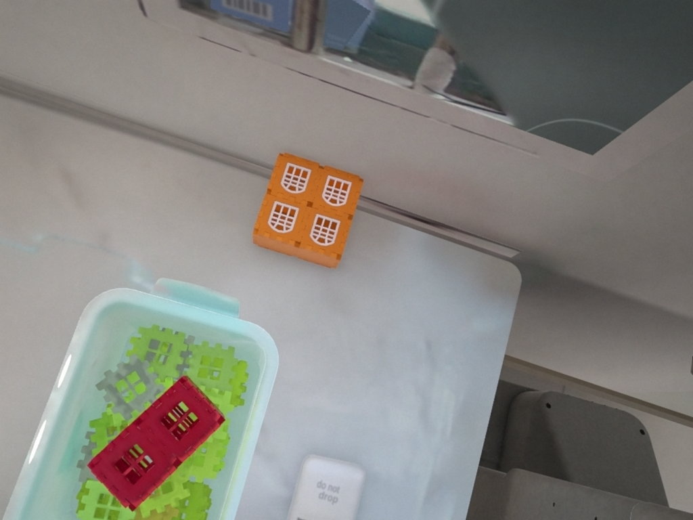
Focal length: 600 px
Which is farther from the spot the photo was taken from, the green tile located at (x=168, y=336) or the red toy block located at (x=128, y=486)?
I'd go with the green tile.
Give me the range from the camera to the surface at (x=338, y=213). Report lengths in mm.
It's roughly 651 mm from the lens.
I need to know which is nearer the camera, the surface at (x=88, y=310) or the surface at (x=197, y=353).
That would be the surface at (x=88, y=310).
Which is the more faraway one, the surface at (x=193, y=388) or the surface at (x=541, y=443)?
The surface at (x=541, y=443) is further.
Which has the lower depth value, the surface at (x=117, y=518) or the surface at (x=308, y=178)?
The closer one is the surface at (x=117, y=518).
